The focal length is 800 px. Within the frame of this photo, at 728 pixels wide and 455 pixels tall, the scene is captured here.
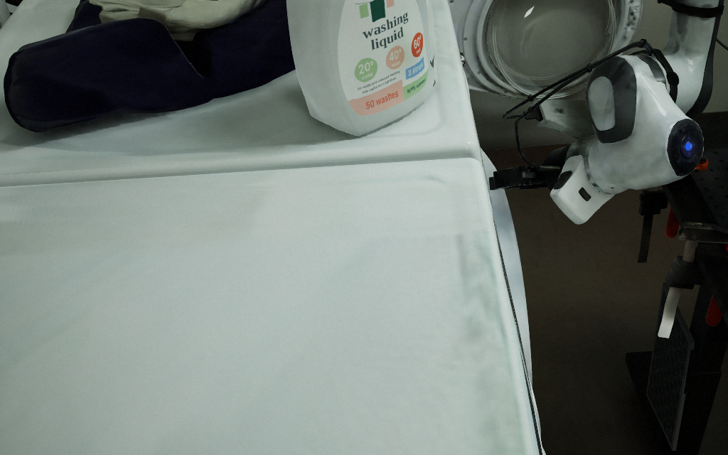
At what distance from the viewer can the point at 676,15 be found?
106.8 cm

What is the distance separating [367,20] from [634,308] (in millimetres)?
1641

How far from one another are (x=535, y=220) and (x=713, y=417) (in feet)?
2.745

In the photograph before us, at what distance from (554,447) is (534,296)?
505 mm

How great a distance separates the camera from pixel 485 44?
2.261m

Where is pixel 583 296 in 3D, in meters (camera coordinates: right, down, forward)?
(0.617, 0.193, 2.259)

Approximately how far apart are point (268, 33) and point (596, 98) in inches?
16.99

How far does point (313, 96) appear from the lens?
2.831 feet

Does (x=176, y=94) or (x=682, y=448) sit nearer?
(x=176, y=94)

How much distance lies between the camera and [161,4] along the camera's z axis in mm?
1039

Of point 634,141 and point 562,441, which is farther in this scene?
point 562,441

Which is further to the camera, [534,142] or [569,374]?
[534,142]

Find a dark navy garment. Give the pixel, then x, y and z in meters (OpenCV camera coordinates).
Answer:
[62,88], at (-0.338, -0.156, 0.901)

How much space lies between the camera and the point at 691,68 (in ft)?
3.479

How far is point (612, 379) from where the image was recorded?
6.642 ft

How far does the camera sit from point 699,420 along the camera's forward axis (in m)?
1.604

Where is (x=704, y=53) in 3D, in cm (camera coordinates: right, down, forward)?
(44.9, -23.0, 106.1)

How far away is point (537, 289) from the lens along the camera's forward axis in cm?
229.4
